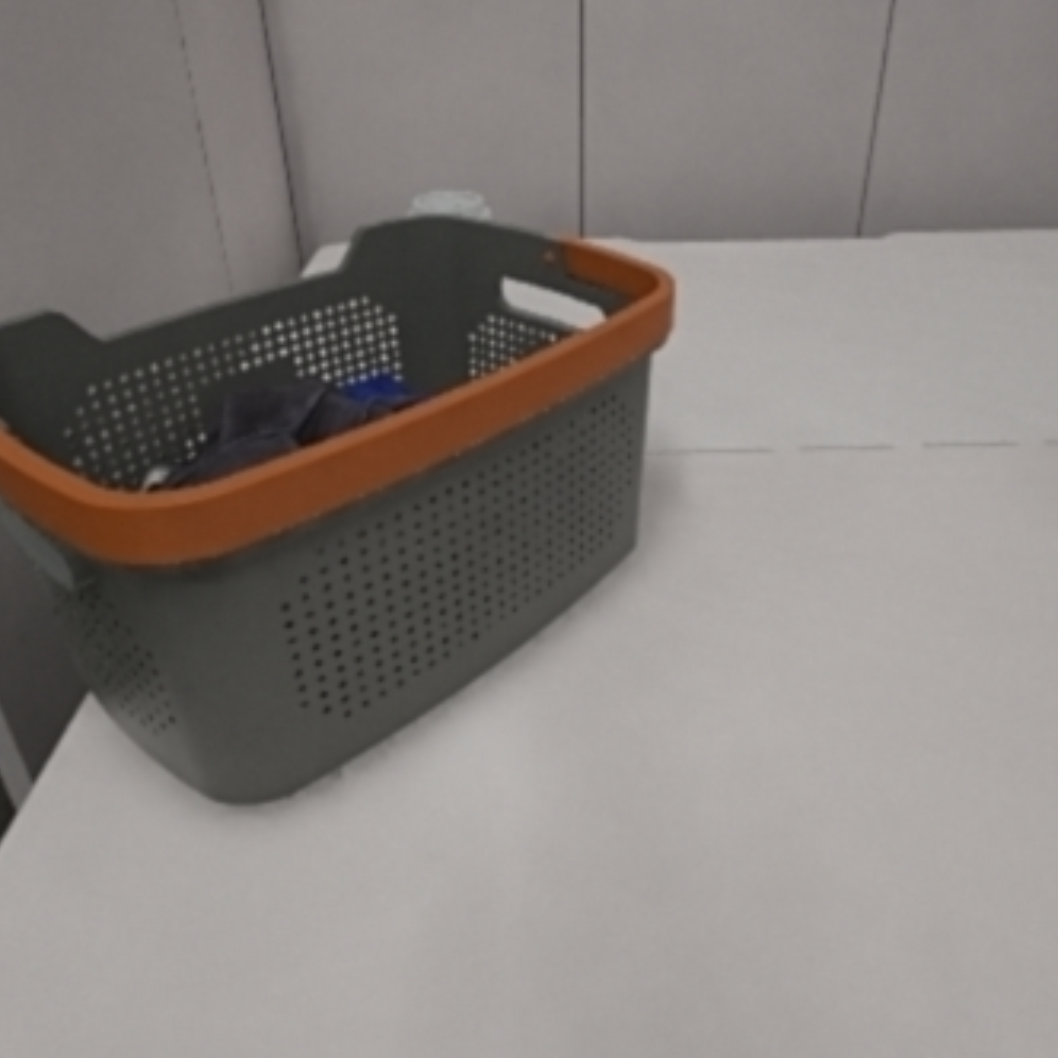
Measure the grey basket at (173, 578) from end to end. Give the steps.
Real size: about 33.5 cm
Edges: (41, 585), (646, 428)
Apparent size = sqrt((646 - 41)^2 + (585 - 428)^2) = 625 px
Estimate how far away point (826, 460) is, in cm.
73.7
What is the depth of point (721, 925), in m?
0.392
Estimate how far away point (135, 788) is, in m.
0.458
